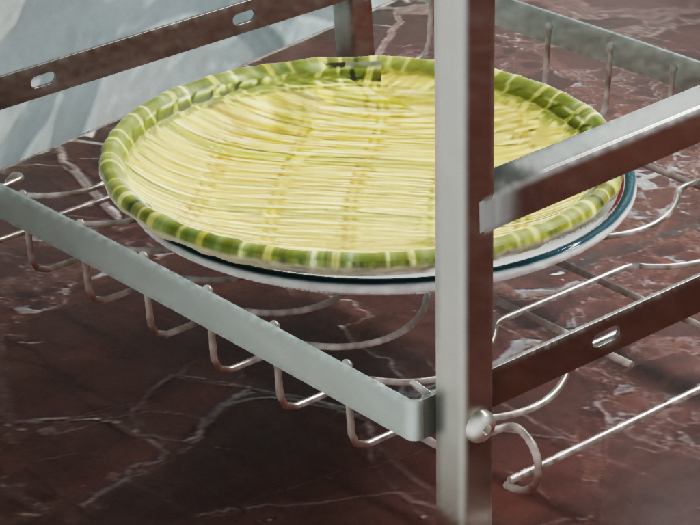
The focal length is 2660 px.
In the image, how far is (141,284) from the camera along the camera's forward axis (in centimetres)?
84.9

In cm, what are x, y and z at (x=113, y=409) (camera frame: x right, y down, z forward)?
(-8.3, 5.2, 93.6)

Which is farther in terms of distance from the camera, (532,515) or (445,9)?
(532,515)

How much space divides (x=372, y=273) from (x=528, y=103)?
0.503 ft

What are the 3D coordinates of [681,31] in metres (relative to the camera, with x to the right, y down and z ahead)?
(0.156, -0.109, 1.251)

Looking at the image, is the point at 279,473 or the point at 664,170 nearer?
the point at 279,473

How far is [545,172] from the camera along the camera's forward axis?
0.739m

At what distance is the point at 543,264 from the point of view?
860 mm

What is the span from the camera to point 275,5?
42.13 inches

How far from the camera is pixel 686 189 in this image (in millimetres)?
1090

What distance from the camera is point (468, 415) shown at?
752mm

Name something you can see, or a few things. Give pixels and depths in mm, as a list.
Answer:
- yellow plate (218,173): 937 mm

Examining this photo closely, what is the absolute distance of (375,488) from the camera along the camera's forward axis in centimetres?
88.3

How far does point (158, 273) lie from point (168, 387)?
0.391ft

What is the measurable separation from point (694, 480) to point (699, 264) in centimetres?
7.7

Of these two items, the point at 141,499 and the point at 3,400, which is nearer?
the point at 141,499

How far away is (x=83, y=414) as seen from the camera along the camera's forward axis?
36.76 inches

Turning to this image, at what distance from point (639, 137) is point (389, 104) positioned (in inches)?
9.33
